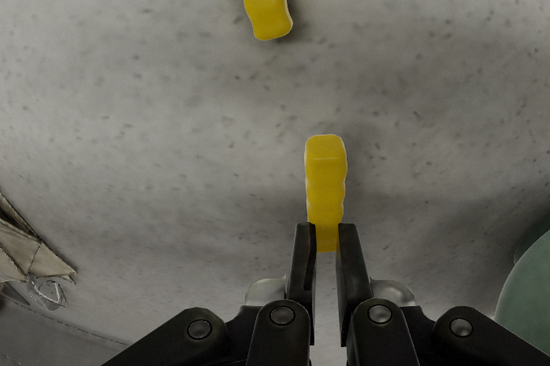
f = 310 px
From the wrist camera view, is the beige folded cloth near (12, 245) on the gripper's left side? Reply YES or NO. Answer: YES.
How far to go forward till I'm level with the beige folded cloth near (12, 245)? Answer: The beige folded cloth near (12, 245) is 46 millimetres ahead.
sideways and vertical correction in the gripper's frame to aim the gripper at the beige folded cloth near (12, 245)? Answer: Aligning the claw with the beige folded cloth near (12, 245) in gripper coordinates takes 276 millimetres to the left and 61 millimetres down.
